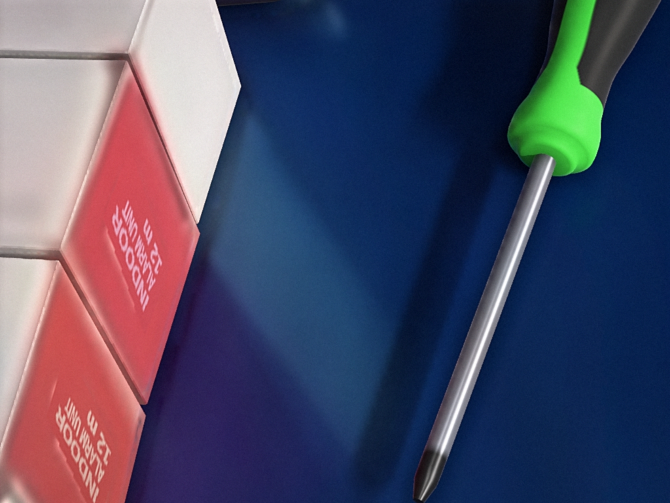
1. For this image, determine the depth of the spot at (534, 355).
17.0in
2. Let me know the depth of the spot at (255, 100).
19.1in
3. Checking: how far is the spot at (487, 351) from my camera right now?
17.1in
4. Determine whether the spot at (565, 464) is positioned at a distance of less than 20in from the camera. Answer yes or no.
yes
5. From where this photo was taken, how far away is the spot at (136, 63)?
16.2in
6. What's the distance from my viewpoint to the spot at (587, 465)?
16.4in
7. Tell me how far into the scene the spot at (257, 371) sits, measured from the camera.
17.3in
